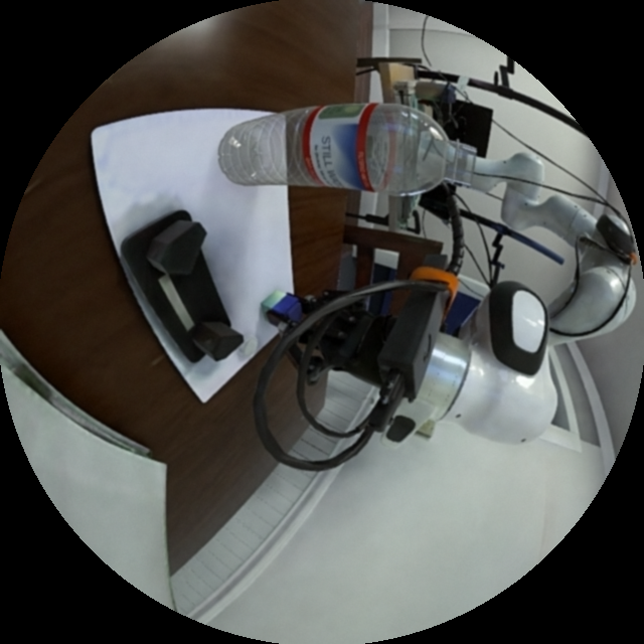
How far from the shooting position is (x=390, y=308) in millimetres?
565

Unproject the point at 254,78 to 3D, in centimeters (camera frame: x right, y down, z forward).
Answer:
(-6.8, -24.4, 12.0)

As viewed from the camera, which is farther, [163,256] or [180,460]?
[180,460]

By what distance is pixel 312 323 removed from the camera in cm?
9.7

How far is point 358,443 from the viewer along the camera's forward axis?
0.099 metres

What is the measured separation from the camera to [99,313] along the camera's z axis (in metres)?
0.111

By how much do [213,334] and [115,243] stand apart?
0.370 ft

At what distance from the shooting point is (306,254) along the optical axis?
0.341 m

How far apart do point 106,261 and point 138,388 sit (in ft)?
0.407

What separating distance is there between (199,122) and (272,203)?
12.7 centimetres

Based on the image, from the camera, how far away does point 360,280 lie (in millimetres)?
533

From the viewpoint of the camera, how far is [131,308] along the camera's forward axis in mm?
137

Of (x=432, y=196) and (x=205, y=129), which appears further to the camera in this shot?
(x=432, y=196)

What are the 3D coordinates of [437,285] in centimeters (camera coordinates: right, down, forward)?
(7.9, -2.5, 13.7)

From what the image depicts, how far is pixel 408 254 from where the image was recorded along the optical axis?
440mm

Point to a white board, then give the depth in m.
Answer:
(146,165), 0.096 m

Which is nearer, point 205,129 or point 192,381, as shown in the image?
point 205,129

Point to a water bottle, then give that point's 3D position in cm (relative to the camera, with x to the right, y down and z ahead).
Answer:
(390,133), at (3.4, -9.3, 7.9)

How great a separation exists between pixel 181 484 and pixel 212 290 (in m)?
0.316
